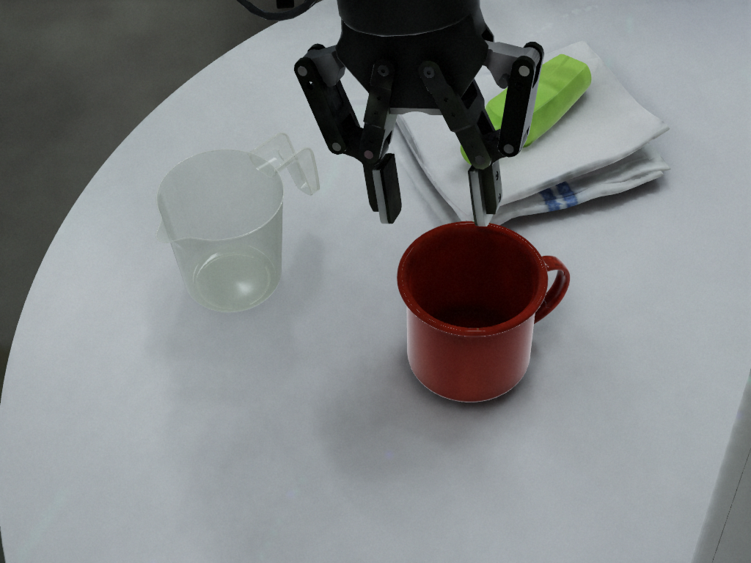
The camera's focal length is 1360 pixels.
The red mug at [483, 339] has a width of 3.7 inches.
Seen from the camera, the red mug at [483, 339] lies at a depth of 31.8 inches.
